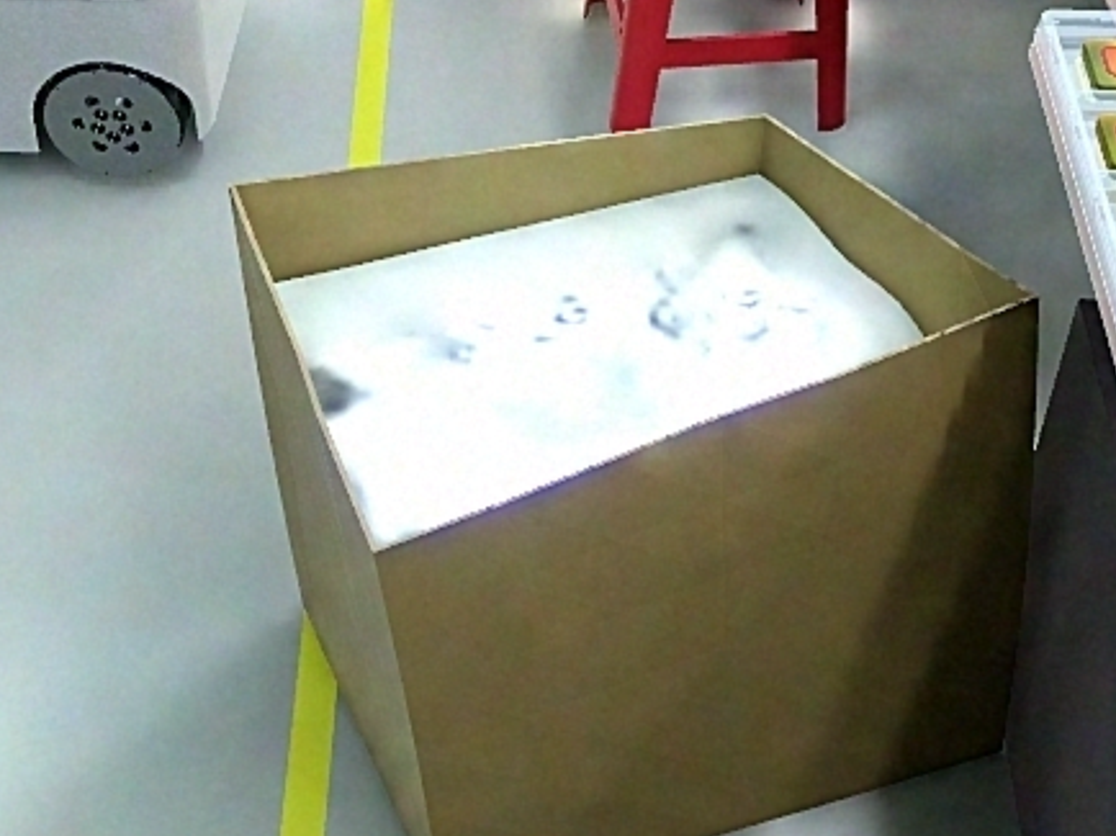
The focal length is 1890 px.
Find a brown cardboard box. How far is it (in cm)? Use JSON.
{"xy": [785, 605], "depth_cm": 164.2}
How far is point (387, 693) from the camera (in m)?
1.654
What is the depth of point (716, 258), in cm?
175.4
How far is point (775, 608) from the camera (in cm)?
164.0
